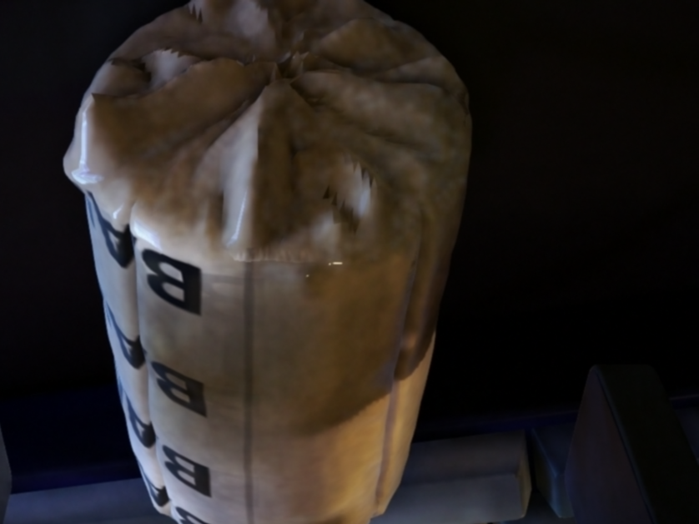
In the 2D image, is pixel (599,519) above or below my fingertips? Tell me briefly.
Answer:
Pixel (599,519) appears below the fingertips in the 2D image.
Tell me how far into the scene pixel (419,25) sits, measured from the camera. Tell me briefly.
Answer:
0.145 m, roughly.
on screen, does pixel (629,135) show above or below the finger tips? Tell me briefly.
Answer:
Pixel (629,135) appears above the finger tips in the picture.
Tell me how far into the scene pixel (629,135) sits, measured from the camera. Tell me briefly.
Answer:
0.161 m, roughly.
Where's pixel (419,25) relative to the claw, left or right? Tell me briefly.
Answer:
For pixel (419,25), it's right.
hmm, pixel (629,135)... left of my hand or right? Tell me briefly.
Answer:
Easy: right.
